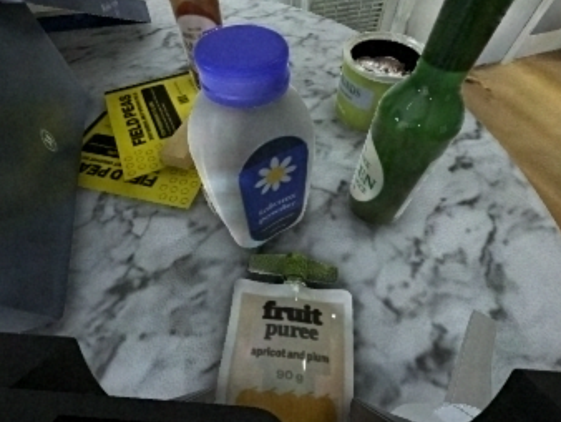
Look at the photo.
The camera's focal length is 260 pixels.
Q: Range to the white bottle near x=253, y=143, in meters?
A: 0.121 m
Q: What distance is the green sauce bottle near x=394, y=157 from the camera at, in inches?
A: 6.0 in
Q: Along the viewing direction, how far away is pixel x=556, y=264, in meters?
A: 0.193 m
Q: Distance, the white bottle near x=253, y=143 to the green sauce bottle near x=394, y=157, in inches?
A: 3.4 in
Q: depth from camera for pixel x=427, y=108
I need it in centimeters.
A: 13.1 cm
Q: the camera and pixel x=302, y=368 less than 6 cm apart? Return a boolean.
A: false
